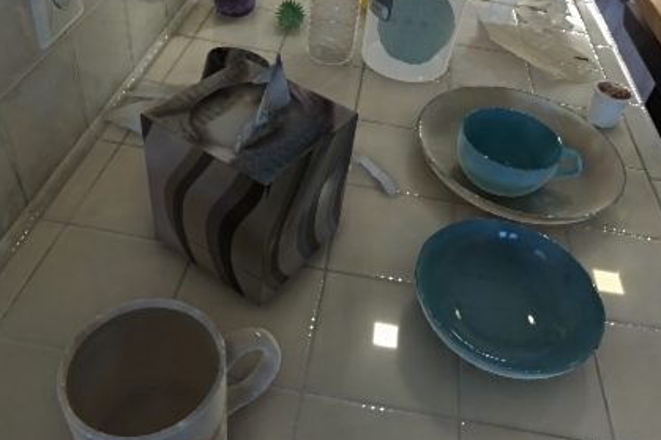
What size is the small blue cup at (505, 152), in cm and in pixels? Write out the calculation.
Physical size ≈ 12.0 cm
Opposite edges: (457, 152), (577, 152)
Size in the image = 577 - 457 = 120 px
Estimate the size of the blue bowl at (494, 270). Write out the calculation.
Physical size ≈ 14.6 cm
Opposite edges: (418, 254), (599, 344)
Size in the image = √((599 - 418)² + (344 - 254)²) = 202 px
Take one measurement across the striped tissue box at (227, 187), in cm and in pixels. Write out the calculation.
Physical size ≈ 16.6 cm
Opposite edges: (182, 255), (297, 84)
Size in the image = √((297 - 182)² + (255 - 84)²) = 206 px
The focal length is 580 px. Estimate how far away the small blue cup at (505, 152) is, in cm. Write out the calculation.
Distance from the camera = focal length · physical size / size in the image = 580 · 12.0 / 120 = 58.0 cm
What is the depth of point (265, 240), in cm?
40.4
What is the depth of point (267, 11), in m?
0.82
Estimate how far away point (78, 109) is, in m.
0.54
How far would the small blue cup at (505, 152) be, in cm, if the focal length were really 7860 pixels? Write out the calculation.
Distance from the camera = focal length · physical size / size in the image = 7860 · 12.0 / 120 = 786.0 cm
